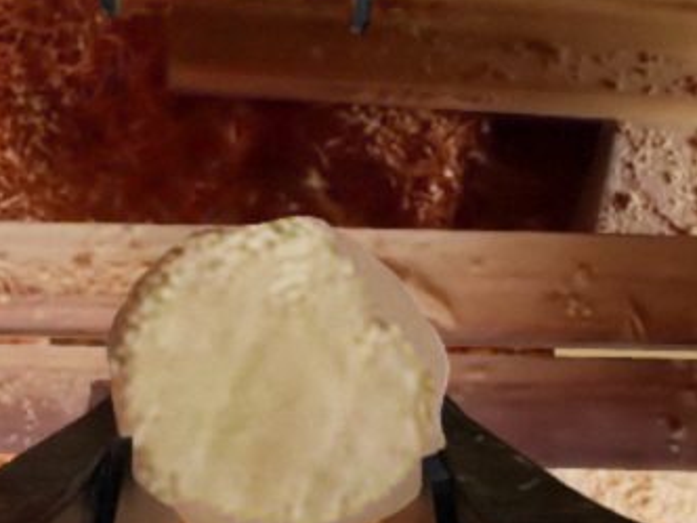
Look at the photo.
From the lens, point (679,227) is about 20.6 in away.
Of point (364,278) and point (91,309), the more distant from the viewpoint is point (91,309).
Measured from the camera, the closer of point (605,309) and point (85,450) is point (85,450).
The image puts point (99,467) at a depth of 3.6 in.
